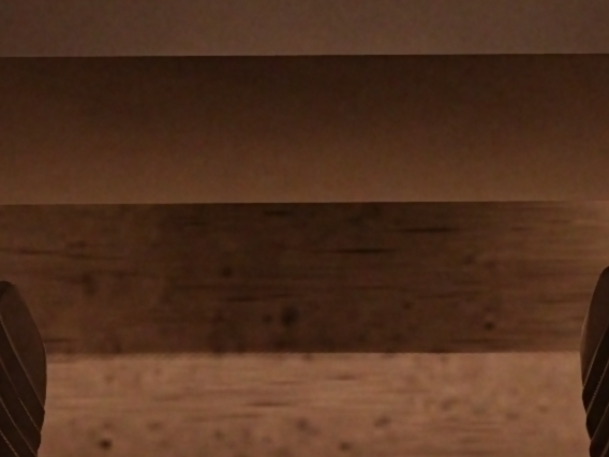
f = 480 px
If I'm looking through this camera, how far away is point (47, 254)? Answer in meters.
0.363 metres.
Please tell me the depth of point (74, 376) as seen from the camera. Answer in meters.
0.350 metres.
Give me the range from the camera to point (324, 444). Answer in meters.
0.340 metres.
